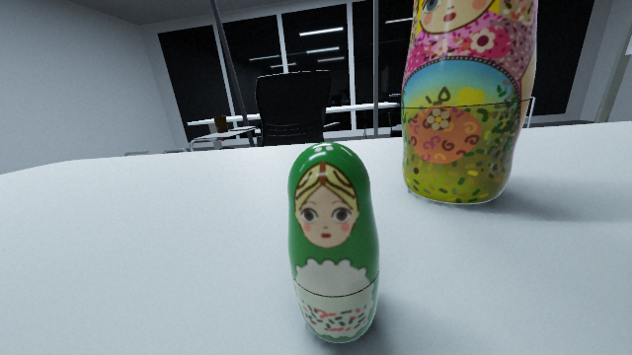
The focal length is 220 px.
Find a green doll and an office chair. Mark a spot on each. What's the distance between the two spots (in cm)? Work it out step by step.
Green doll: at (347, 256), depth: about 6.2 cm
Office chair: at (302, 108), depth: about 133.2 cm
Gap in the image plane: about 44.3 cm
Depth gap = 133.2 - 6.2 = 127.0 cm
Total distance = sqrt(gap in the image plane^2 + depth gap^2) = sqrt(44.3^2 + 127.0^2) = 134.5 cm
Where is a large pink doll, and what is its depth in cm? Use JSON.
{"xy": [452, 165], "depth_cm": 14.7}
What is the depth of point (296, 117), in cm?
138.0
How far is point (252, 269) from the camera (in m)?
0.115
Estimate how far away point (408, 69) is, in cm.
15.7
